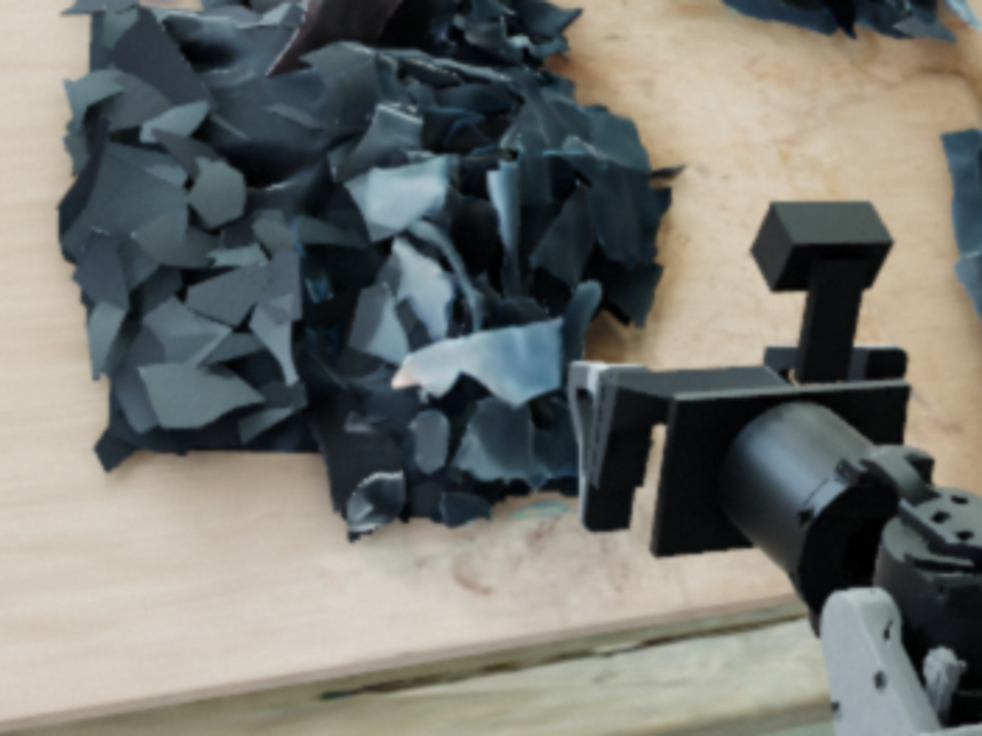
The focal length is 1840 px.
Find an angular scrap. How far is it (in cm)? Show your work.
Location: (412, 186)
Endpoints: (361, 212), (450, 170)
Span in pixels = √((450 − 361)² + (212 − 170)²) = 98 px
Real span ≈ 4.8 cm
Depth = focal length × real span / span in pixels = 1840 × 4.8 / 98 = 90.1 cm
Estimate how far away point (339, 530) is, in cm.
88.1
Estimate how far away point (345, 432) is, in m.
0.89
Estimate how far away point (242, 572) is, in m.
0.86
